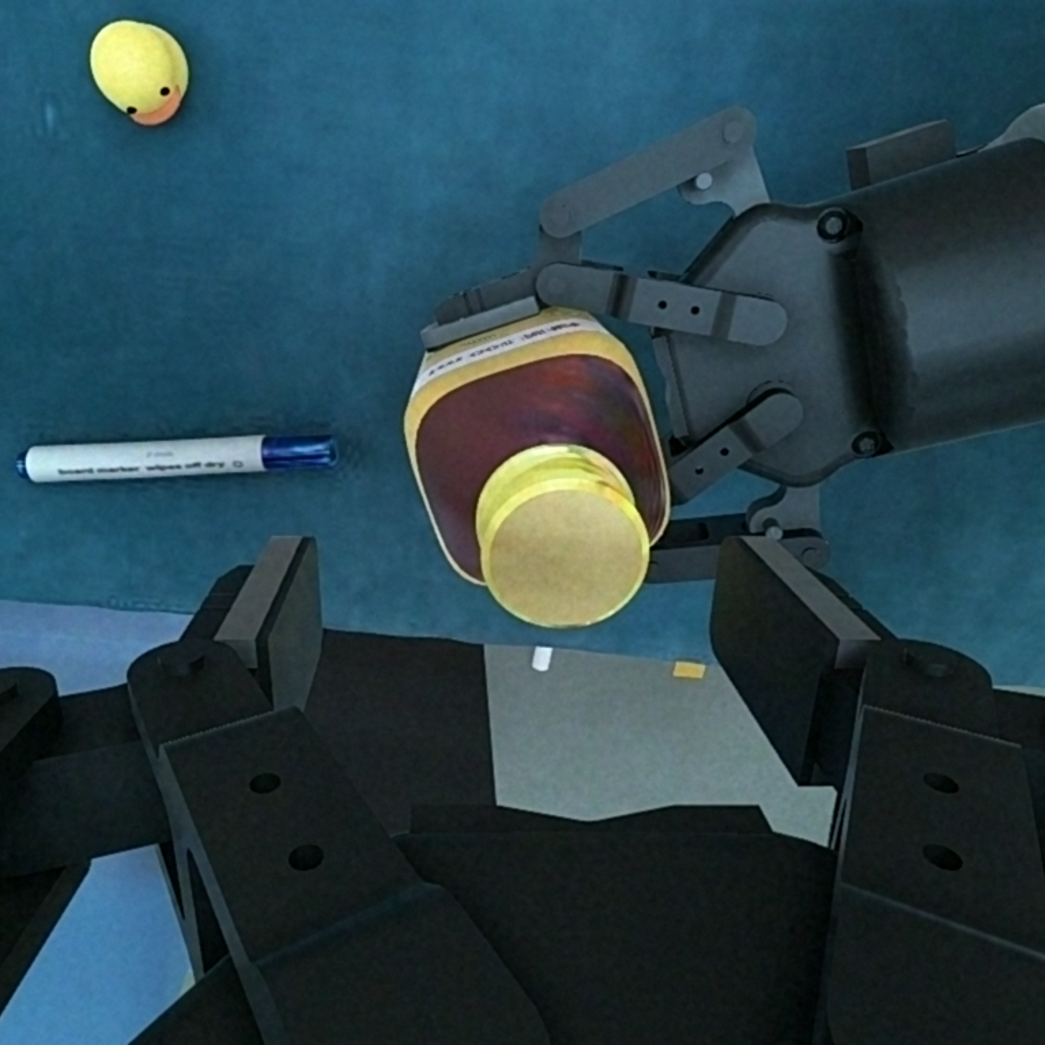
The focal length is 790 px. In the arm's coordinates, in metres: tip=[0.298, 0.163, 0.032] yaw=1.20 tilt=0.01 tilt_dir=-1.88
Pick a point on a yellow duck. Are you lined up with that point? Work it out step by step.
Yellow duck: at (151, 64)
Spot straight below the gripper: (511, 559)
Gap right in the picture ≈ -0.123 m
Gap up in the picture ≈ 0.112 m
Picture right, in the arm's axes = (cos(yaw), sin(yaw)) = (cos(1.20), sin(1.20)) = (0.362, 0.932)
Picture up, in the arm's axes = (-sin(yaw), cos(yaw)) = (-0.932, 0.362)
Move = gap right × picture right + gap up × picture up = -0.123 × (0.362, 0.932) + 0.112 × (-0.932, 0.362) = (-0.149, -0.074) m
New position = tip + move = (0.298, 0.163) + (-0.149, -0.074) = (0.149, 0.089) m
Length of the move = √((-0.149)² + (-0.074)²) = 0.166 m
Lined up (within 0.02 m)? 0.166 ≥ 0.02, so no
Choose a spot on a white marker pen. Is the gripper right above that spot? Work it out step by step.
White marker pen: at (172, 464)
Spot straight below the gripper: (511, 559)
Gap right in the picture ≈ -0.139 m
Gap up in the picture ≈ -0.046 m (measured in the arm's xy plane; from this camera angle, the point appears above the landing spot)
Picture right, in the arm's axes = (cos(yaw), sin(yaw)) = (cos(1.20), sin(1.20)) = (0.362, 0.932)
Picture up, in the arm's axes = (-sin(yaw), cos(yaw)) = (-0.932, 0.362)
Move = gap right × picture right + gap up × picture up = -0.139 × (0.362, 0.932) + (-0.046) × (-0.932, 0.362) = (-0.007, -0.146) m
New position = tip + move = (0.298, 0.163) + (-0.007, -0.146) = (0.291, 0.017) m
Length of the move = √((-0.007)² + (-0.146)²) = 0.146 m
Lined up (within 0.02 m)? 0.146 ≥ 0.02, so no
